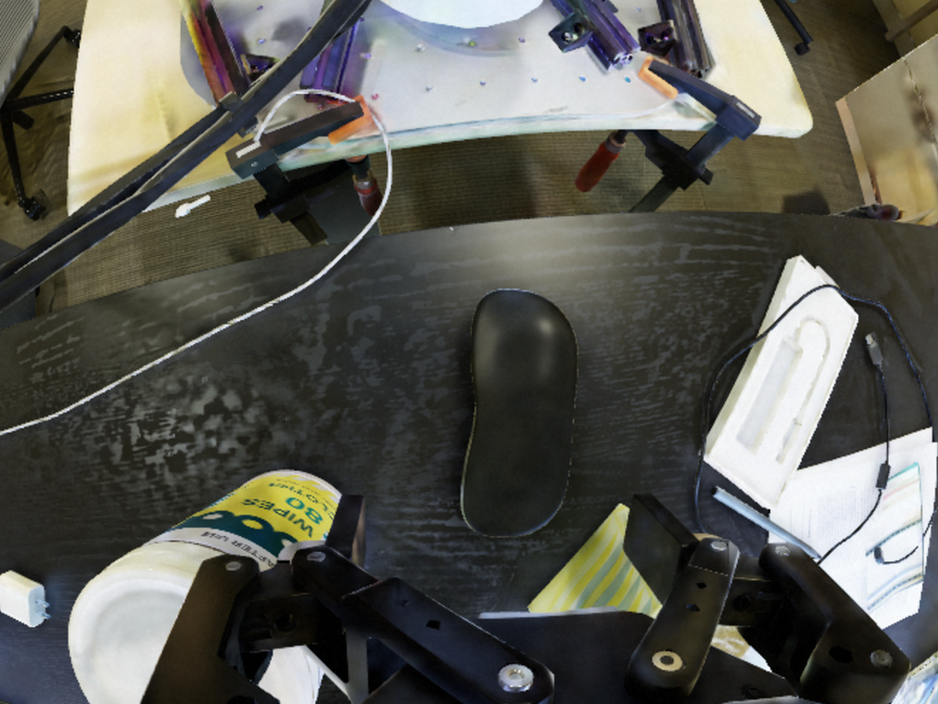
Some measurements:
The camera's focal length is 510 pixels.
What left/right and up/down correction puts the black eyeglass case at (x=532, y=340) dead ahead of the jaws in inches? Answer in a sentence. Centering the claw on the black eyeglass case at (x=532, y=340) means moving it 1.9 in right and 1.6 in up.
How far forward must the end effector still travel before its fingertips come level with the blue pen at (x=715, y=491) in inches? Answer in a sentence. To be level with the blue pen at (x=715, y=491), the gripper must still advance 6.9 in.
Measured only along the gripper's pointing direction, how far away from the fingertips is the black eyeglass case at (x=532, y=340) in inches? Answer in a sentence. Ignoring sideways offset, the black eyeglass case at (x=532, y=340) is ahead of the fingertips along the tool axis by 6.3 in.
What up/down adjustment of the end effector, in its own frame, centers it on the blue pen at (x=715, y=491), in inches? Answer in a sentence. The up/down offset of the blue pen at (x=715, y=491) from the tool axis, in the gripper's frame, is 3.1 in down.
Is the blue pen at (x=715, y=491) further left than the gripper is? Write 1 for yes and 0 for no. 0
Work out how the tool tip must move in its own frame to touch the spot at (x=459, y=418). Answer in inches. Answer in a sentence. In the end effector's own frame, reaching the spot at (x=459, y=418) takes a move of 0.2 in right, 0.8 in down and 7.7 in forward.
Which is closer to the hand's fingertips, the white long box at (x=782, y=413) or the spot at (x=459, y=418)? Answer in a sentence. From the fingertips, the nearer of the white long box at (x=782, y=413) and the spot at (x=459, y=418) is the spot at (x=459, y=418).
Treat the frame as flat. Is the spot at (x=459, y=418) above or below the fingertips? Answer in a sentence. The spot at (x=459, y=418) appears above the fingertips in the frame.
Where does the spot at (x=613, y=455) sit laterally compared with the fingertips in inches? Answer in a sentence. Lining my fingers up with the spot at (x=613, y=455) takes a sideways move of 4.9 in right.
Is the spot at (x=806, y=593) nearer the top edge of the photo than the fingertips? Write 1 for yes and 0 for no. 0.
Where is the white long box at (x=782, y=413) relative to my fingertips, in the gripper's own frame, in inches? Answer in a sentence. The fingertips will meet the white long box at (x=782, y=413) after a gripper-frame move of 11.1 in right, 0.5 in down and 7.1 in forward.
